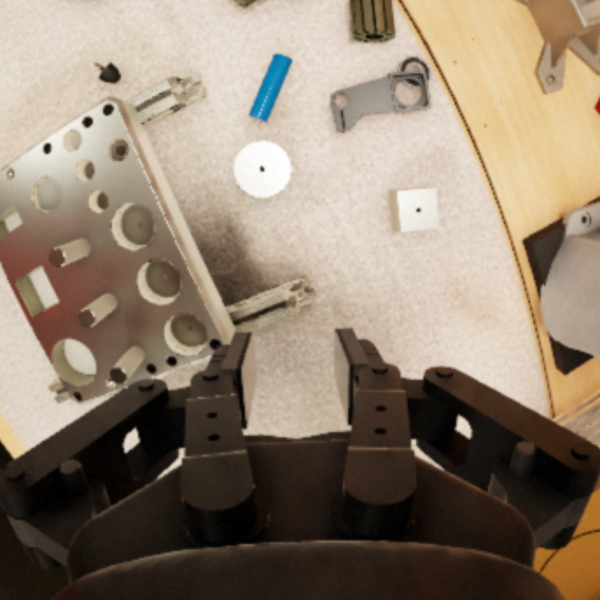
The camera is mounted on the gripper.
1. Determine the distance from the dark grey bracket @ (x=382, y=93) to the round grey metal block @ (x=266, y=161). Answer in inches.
around 4.8in
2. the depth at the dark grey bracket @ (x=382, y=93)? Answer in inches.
around 13.2in
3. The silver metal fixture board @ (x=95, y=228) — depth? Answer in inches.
around 12.5in
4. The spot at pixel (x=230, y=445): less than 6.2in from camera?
yes
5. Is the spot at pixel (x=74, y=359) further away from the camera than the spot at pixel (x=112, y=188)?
yes
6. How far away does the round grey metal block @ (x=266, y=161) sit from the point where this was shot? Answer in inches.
around 13.3in
